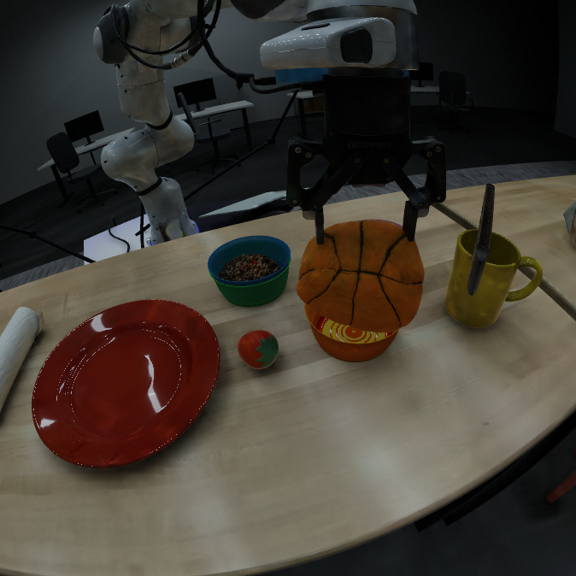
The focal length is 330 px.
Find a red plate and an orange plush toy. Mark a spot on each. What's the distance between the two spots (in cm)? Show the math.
Red plate: at (129, 374), depth ≈ 37.8 cm
Orange plush toy: at (379, 266), depth ≈ 28.8 cm
Difference across the image ≈ 30.2 cm
Depth difference = 37.8 − 28.8 = 9.0 cm
Total distance = √(difference across the image² + depth difference²) = √(30.2² + 9.0²) = 31.5 cm
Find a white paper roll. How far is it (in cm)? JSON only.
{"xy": [25, 332], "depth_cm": 42.6}
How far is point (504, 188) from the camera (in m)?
0.681
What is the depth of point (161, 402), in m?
0.343
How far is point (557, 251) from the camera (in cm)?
44.4
